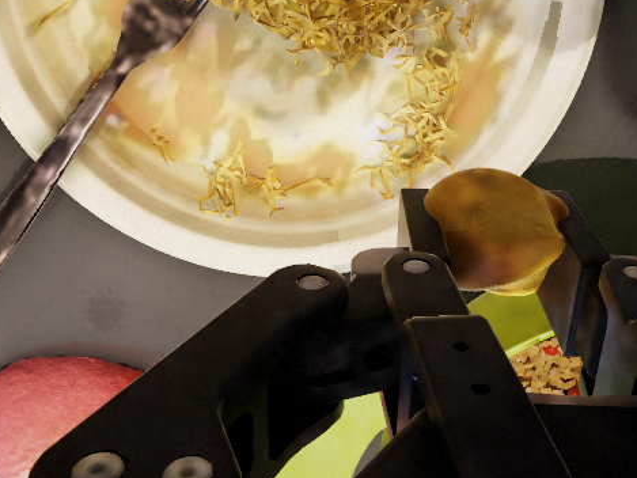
How far is the surface at 273,29 from where the picture was taken in cm? Number only. Answer: 26.2
How far is the fork at 141,11 from where the picture was taken in cm? Number only. Answer: 25.8
How far is the plate at 223,83 from where the picture was taken in cm? Number only. Answer: 27.5
How far is the surface at 375,94 from where the picture was taken in cm? Number only. Answer: 27.5
How far is the surface at 156,283 from where the picture was taken in cm? Number only. Answer: 31.6
How far is the surface at 406,223 from where the picture was taken in cm? Number only. Answer: 14.6
How far from the camera would you say the surface at 194,156 is in cm? Number only. Answer: 28.8
